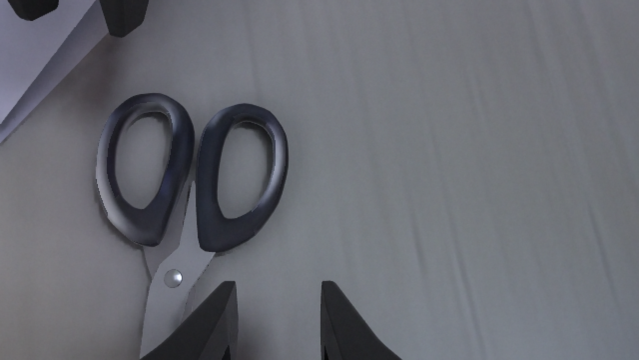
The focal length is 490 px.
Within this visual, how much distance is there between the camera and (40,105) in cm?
17.4

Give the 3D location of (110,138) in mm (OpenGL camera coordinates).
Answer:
(-69, 14, -162)

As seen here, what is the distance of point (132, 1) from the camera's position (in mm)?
124

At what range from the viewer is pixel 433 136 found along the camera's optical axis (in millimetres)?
177

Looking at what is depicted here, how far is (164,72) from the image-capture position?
17.9 cm

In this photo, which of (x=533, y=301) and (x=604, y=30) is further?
(x=604, y=30)

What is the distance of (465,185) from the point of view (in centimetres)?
17.3

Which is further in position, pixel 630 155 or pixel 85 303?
pixel 630 155

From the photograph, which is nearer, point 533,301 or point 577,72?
point 533,301

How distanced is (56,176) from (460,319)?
0.145m

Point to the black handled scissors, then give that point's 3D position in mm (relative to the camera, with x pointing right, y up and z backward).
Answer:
(177, 239), at (-46, -19, -159)

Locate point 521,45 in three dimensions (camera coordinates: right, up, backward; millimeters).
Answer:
(78, 52, -188)

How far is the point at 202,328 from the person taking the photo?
0.086m

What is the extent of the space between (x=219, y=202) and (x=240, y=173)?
1.2 cm

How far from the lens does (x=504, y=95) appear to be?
182 mm

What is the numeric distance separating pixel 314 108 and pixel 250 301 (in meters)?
0.071

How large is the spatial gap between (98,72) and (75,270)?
0.071 metres

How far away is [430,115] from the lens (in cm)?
17.9
